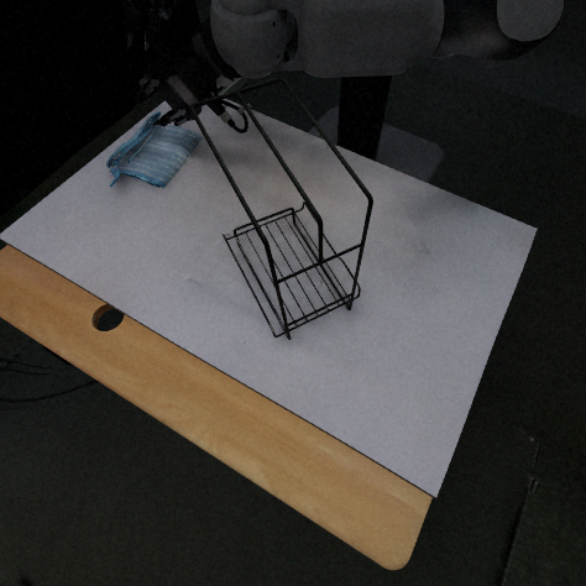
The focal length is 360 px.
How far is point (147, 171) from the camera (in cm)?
65.7
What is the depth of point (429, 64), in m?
1.939
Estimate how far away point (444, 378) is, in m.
0.516
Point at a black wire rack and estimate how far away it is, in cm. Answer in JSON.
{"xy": [245, 205], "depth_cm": 31.3}
